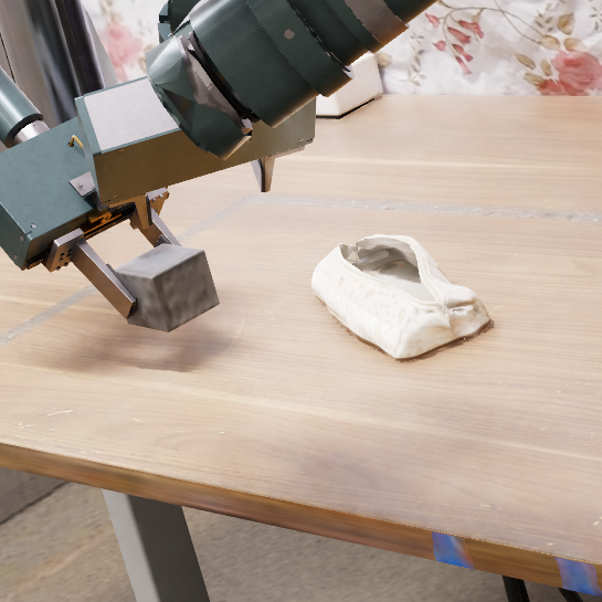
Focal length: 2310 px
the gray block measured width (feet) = 0.2
